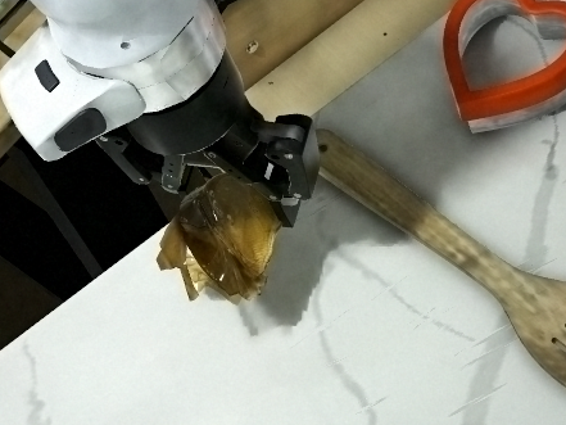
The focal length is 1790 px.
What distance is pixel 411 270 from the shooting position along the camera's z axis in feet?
3.824

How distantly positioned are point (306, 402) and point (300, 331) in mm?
51

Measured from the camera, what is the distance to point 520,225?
3.811 feet

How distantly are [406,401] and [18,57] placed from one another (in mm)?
324

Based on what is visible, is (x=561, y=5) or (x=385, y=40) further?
(x=385, y=40)

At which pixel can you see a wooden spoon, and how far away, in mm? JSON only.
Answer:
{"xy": [540, 319], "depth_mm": 1115}

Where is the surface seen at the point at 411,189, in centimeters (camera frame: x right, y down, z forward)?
(8.6, -1.5, 119.8)

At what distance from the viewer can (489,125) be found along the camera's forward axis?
47.24 inches

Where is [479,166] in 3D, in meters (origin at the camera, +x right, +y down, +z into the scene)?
(0.131, -0.031, 1.193)

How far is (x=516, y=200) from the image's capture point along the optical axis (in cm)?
117.2

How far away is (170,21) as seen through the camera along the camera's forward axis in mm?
951

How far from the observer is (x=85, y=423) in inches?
46.09

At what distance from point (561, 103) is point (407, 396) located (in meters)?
0.230

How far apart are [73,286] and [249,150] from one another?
3.780 ft

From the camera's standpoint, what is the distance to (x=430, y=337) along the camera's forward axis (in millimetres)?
1137

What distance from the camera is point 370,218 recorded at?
3.918 feet

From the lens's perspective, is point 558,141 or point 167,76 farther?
point 558,141

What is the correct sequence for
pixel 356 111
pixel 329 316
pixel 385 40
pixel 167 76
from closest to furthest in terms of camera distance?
1. pixel 167 76
2. pixel 329 316
3. pixel 356 111
4. pixel 385 40
